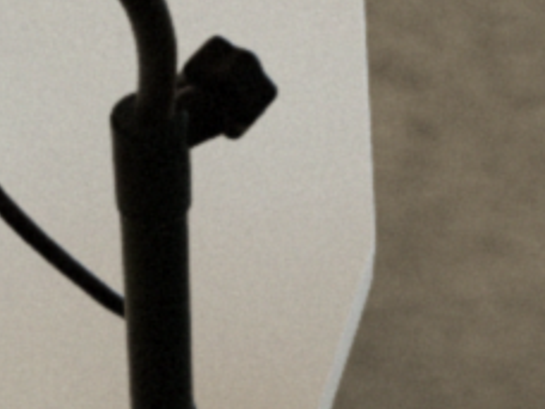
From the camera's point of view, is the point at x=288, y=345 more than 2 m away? no
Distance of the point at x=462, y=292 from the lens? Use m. 2.05
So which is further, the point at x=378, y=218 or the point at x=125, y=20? point at x=378, y=218
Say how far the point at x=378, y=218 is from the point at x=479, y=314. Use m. 0.16
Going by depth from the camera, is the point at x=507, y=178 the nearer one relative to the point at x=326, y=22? no
